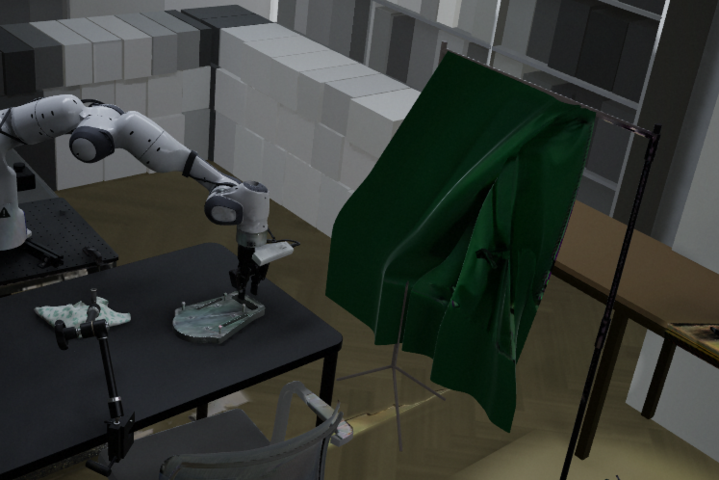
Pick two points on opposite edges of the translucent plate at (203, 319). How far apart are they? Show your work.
Real size ≈ 28.0 cm
Opposite edges: (172, 328), (264, 309)
Size in pixels = √((264 − 172)² + (328 − 309)²) = 94 px
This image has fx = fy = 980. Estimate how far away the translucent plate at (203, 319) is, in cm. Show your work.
Distance from the camera = focal length × real size / size in pixels = 980 × 28.0 / 94 = 291.9 cm
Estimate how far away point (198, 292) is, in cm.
294.5
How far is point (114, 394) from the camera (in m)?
2.30
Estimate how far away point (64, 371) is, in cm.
252.6
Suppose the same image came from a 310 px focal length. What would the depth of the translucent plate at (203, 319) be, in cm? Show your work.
Distance from the camera = focal length × real size / size in pixels = 310 × 28.0 / 94 = 92.3 cm
